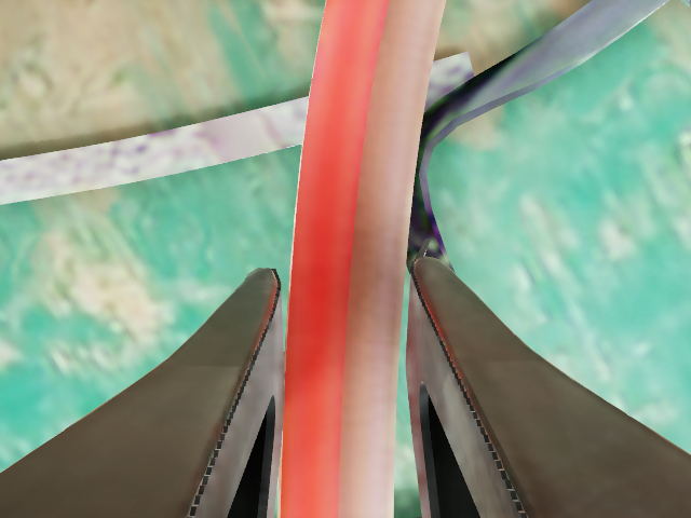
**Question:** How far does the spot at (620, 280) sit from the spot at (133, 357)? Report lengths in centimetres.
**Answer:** 9.9

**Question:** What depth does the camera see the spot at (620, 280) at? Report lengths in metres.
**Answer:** 0.152

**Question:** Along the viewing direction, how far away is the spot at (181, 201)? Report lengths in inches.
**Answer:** 6.0

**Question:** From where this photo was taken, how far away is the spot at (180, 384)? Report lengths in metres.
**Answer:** 0.069

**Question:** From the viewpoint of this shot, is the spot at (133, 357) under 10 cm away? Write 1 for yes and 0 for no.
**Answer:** 0

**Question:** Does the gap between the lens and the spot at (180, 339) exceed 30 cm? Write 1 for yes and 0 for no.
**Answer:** 0

